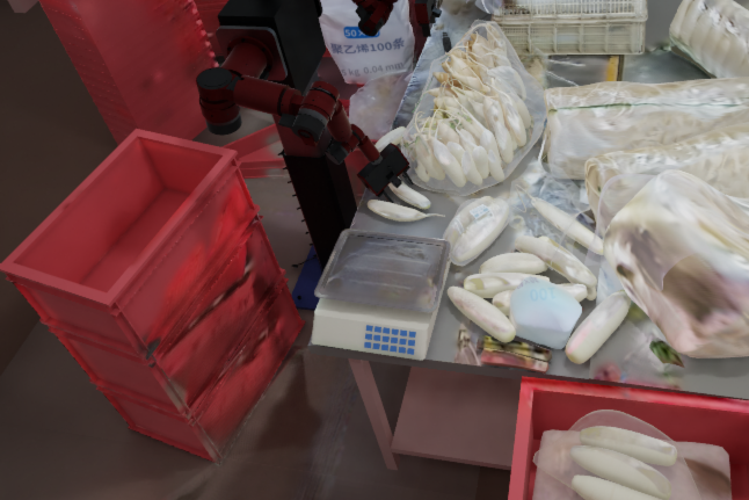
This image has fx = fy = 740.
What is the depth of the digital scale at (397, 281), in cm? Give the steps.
True size ≈ 35.3 cm
Opposite edges: (317, 282), (440, 301)
Size in pixels = √((440 - 317)² + (301 - 282)²) = 124 px
Depth = focal length · true size / size in pixels = 740 · 35.3 / 124 = 210.7 cm
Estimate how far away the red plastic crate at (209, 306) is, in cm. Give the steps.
True size ≈ 80.7 cm
Opposite edges: (91, 382), (259, 215)
Size in pixels = √((259 - 91)² + (382 - 215)²) = 237 px
Depth = focal length · true size / size in pixels = 740 · 80.7 / 237 = 252.0 cm
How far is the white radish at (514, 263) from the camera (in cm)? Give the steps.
True size ≈ 17.6 cm
Opposite edges: (483, 262), (545, 264)
Size in pixels = √((545 - 483)² + (264 - 262)²) = 62 px
Depth = focal length · true size / size in pixels = 740 · 17.6 / 62 = 210.1 cm
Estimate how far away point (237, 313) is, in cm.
261.7
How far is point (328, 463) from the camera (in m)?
2.61
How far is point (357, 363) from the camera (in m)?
2.11
